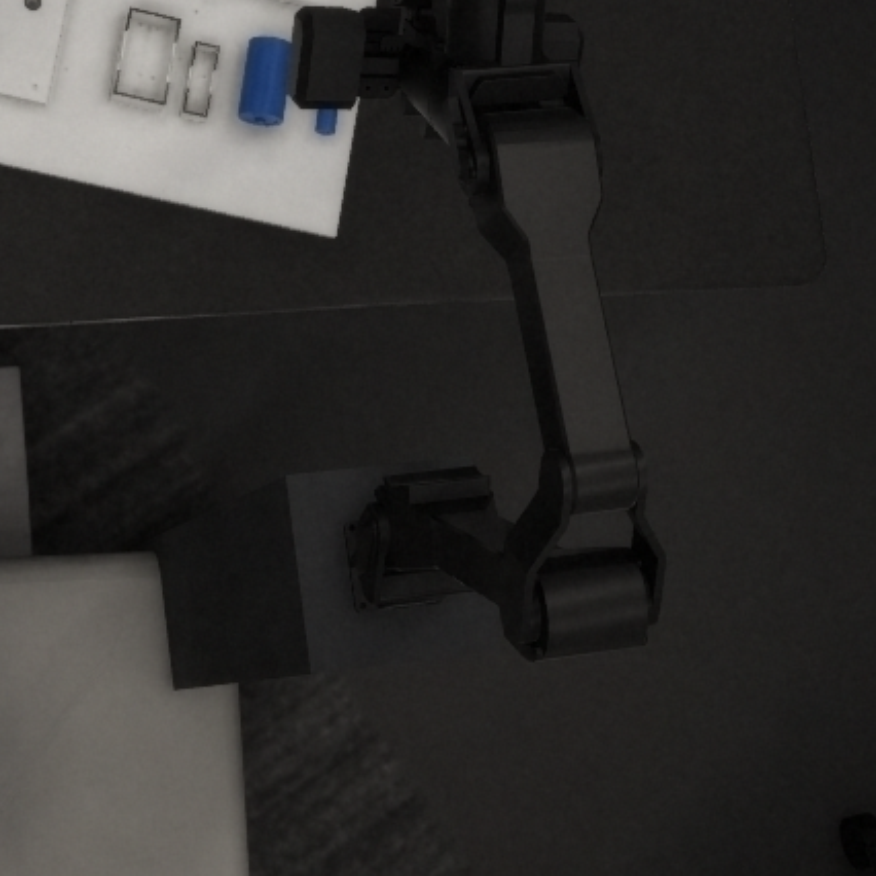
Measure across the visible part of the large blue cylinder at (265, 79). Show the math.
True size ≈ 6.4 cm
Edges: (259, 125), (272, 37)
Apparent size = √((272 - 259)² + (125 - 37)²) = 89 px
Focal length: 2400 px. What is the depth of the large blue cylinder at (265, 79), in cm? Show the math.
Depth = focal length · true size / apparent size = 2400 · 6.4 / 89 = 172.6 cm
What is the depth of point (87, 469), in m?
2.421
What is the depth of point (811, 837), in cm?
250.4
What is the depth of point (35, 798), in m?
2.125
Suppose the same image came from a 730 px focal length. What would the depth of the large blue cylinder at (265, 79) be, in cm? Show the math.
Depth = focal length · true size / apparent size = 730 · 6.4 / 89 = 52.5 cm
